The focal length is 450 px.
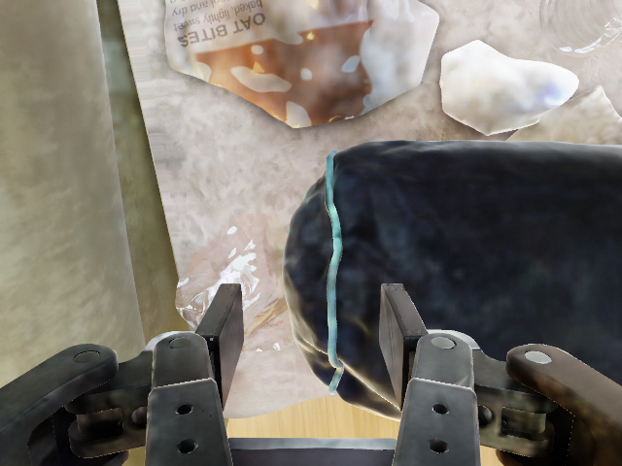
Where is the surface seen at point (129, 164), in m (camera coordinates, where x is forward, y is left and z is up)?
(0.478, 0.194, 0.073)

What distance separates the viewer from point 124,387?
0.094 metres

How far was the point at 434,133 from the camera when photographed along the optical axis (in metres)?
0.341

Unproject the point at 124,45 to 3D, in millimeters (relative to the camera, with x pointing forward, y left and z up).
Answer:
(483, 201, 203)

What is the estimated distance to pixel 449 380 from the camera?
0.087 metres

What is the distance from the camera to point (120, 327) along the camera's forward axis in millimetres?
335

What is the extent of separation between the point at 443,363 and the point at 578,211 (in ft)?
0.498

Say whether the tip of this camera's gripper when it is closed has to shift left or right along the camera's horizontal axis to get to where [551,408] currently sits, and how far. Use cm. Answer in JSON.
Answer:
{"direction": "right", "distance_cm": 5.0}

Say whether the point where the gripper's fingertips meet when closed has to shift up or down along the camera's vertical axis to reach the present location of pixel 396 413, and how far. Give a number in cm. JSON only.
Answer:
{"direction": "down", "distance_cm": 7.1}

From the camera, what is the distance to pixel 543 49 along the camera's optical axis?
0.325m

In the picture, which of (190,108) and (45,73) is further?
(190,108)

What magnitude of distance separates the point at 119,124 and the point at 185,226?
16.7 cm

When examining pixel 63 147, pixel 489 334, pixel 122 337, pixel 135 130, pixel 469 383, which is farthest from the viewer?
pixel 135 130

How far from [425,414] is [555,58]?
1.113ft

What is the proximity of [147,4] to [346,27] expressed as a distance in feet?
0.484

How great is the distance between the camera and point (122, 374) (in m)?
0.099

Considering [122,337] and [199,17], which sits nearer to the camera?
[199,17]

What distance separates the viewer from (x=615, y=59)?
32.6 cm

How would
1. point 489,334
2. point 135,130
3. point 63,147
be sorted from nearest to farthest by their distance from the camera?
point 489,334 < point 63,147 < point 135,130

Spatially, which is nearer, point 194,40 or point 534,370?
point 534,370

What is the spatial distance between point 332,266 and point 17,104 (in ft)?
0.675

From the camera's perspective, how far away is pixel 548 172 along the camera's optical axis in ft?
0.714

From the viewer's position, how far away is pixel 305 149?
1.136 ft

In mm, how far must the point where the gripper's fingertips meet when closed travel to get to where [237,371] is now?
270

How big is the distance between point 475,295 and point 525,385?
0.325ft

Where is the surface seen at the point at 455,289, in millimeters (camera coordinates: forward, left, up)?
(191, -62, -24)

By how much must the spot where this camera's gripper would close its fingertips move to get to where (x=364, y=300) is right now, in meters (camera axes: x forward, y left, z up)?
(0.053, -0.024, -0.005)
